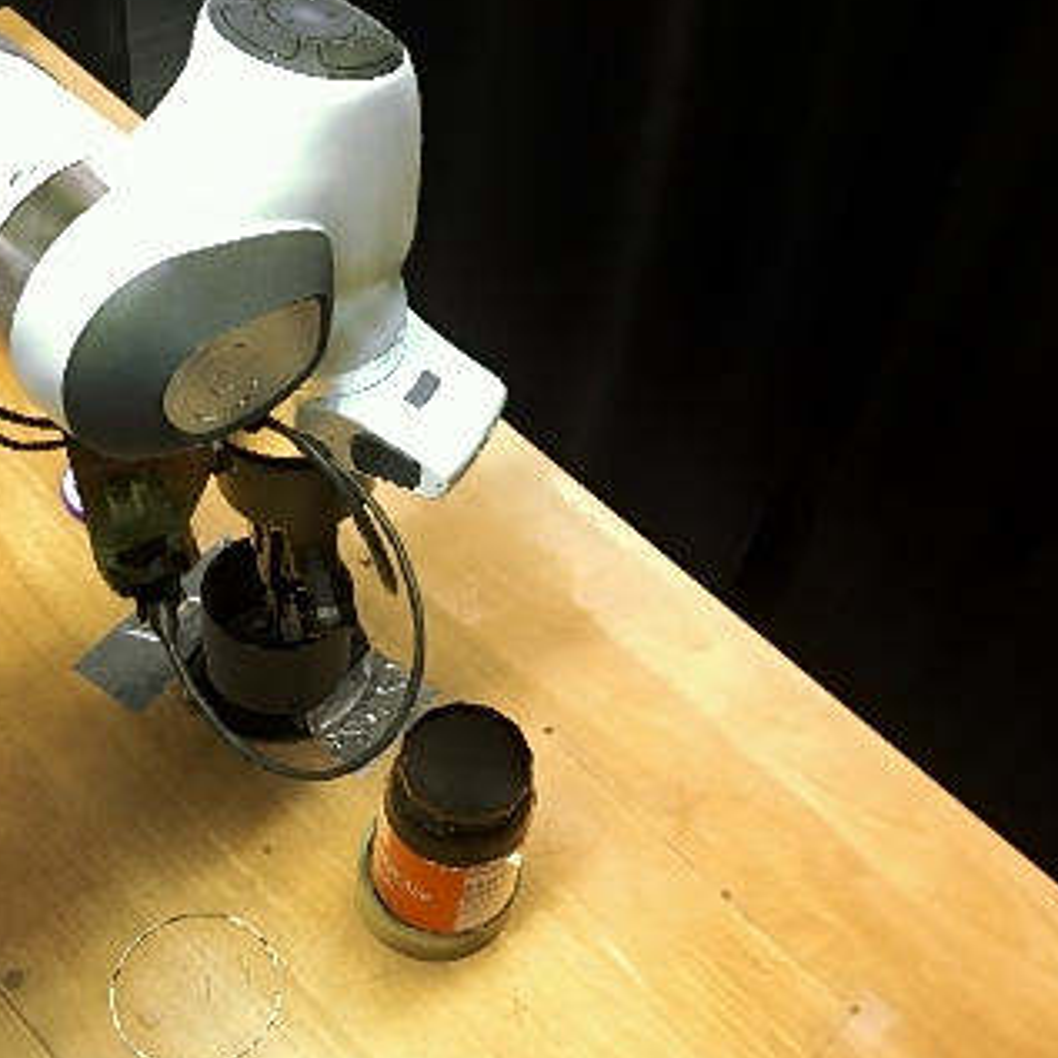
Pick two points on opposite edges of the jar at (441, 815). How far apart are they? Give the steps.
Real size ≈ 7.0 cm
Endpoints: (380, 803), (530, 833)
Size in the image = sqrt((530 - 380)^2 + (833 - 803)^2) = 153 px
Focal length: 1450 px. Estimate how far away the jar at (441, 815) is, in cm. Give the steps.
Depth = focal length * real size / size in the image = 1450 * 7.0 / 153 = 66.3 cm
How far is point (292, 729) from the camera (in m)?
0.79
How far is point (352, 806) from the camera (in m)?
0.77
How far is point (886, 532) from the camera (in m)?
1.16
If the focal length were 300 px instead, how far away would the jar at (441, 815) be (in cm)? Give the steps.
Depth = focal length * real size / size in the image = 300 * 7.0 / 153 = 13.7 cm
